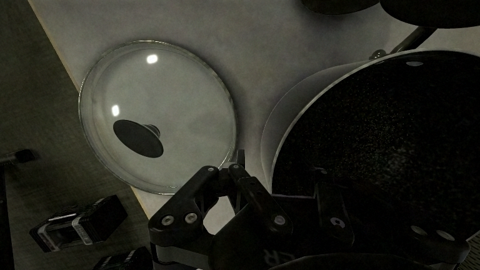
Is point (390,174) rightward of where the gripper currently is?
Yes

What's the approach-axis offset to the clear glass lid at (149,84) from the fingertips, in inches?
Approx. 2.1 inches

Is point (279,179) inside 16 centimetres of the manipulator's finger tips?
Yes

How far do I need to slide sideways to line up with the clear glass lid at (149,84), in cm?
Left by 14.7 centimetres

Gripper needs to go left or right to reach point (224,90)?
Left

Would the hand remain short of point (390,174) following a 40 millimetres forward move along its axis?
Yes

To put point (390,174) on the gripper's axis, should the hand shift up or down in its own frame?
Down

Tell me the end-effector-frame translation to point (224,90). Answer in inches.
Left by 2.1 inches, up by 2.7 inches, forward by 2.6 inches

